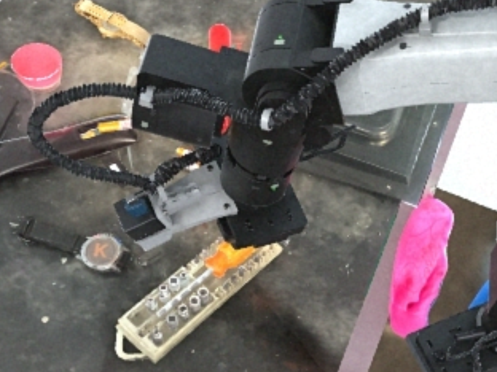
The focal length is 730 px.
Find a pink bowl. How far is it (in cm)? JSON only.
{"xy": [45, 67], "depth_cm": 91.8}
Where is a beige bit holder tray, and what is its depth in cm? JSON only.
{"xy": [136, 325], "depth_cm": 77.7}
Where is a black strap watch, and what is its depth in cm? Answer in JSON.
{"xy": [93, 253], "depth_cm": 81.0}
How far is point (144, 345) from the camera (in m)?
0.759
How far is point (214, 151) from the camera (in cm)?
58.2
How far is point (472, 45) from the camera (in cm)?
44.3
